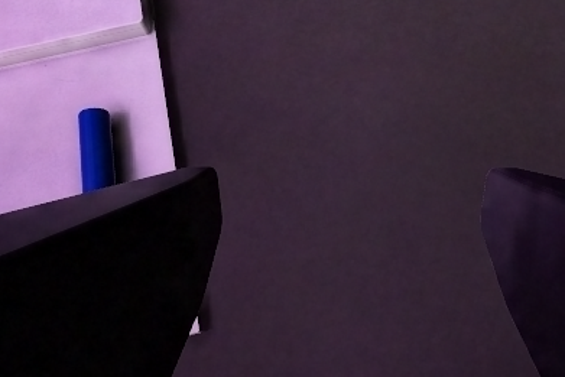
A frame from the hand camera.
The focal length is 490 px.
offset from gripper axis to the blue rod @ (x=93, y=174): 4.7 in to the left; 3.0 in down
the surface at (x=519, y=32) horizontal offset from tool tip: 4.2 in to the right
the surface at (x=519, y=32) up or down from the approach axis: down
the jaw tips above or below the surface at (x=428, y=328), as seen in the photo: above
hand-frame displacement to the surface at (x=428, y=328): 1.6 in to the right; 5.4 in down; 4.1 in forward
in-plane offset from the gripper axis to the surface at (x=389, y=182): 1.0 in to the right; 3.6 in down
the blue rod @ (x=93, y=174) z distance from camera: 9.2 in
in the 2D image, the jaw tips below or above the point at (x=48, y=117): below
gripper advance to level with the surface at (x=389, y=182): 6.2 in
